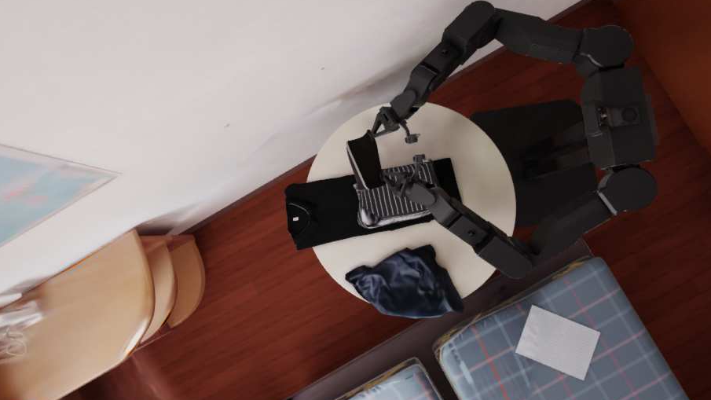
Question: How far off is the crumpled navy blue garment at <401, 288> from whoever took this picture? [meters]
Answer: 1.58m

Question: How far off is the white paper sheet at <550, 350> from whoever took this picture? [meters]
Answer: 1.75m

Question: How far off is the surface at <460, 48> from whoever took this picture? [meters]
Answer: 1.22m

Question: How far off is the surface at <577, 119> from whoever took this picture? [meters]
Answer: 2.12m

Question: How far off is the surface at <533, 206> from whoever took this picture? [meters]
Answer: 2.10m

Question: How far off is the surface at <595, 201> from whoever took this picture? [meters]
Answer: 1.19m

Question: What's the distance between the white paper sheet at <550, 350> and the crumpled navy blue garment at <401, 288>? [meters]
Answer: 0.72m

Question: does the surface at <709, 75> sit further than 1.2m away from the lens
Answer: yes

